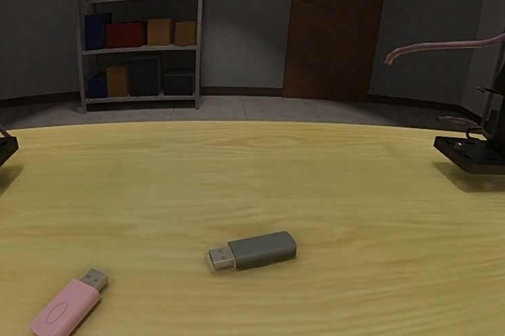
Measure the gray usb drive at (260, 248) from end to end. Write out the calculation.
Real size ≈ 3.9 cm
Edge pixels: (233, 255), (295, 241)
Apparent size = √((295 − 233)² + (255 − 241)²) = 64 px
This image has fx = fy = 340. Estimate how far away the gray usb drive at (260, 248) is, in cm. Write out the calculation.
Distance = focal length × real size / apparent size = 340 × 3.9 / 64 = 20.7 cm
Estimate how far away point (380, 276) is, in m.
0.200
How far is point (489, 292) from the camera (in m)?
0.192
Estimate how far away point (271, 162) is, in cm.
31.8
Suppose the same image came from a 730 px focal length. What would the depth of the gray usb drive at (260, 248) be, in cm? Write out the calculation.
Distance = focal length × real size / apparent size = 730 × 3.9 / 64 = 44.5 cm
